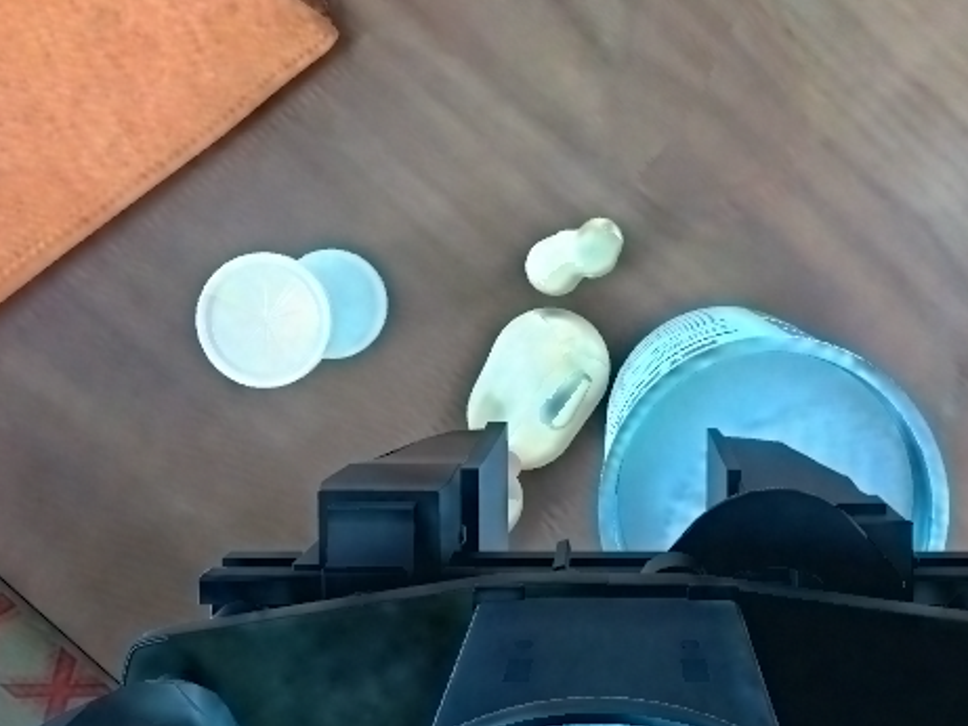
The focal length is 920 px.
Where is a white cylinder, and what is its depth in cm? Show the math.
Pixel: (255, 343)
Edge pixels: (288, 256), (293, 381)
Size in pixels = √((293 - 288)² + (381 - 256)²) = 125 px
Real size ≈ 2.7 cm
Depth = focal length × real size / size in pixels = 920 × 2.7 / 125 = 19.9 cm
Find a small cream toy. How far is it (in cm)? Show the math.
Pixel: (572, 361)
Edge pixels: (479, 379), (570, 441)
Size in pixels = √((570 - 479)² + (441 - 379)²) = 110 px
Real size ≈ 2.8 cm
Depth = focal length × real size / size in pixels = 920 × 2.8 / 110 = 23.4 cm
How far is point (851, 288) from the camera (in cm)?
24.8
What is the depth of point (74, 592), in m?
0.252
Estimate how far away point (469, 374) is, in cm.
24.9
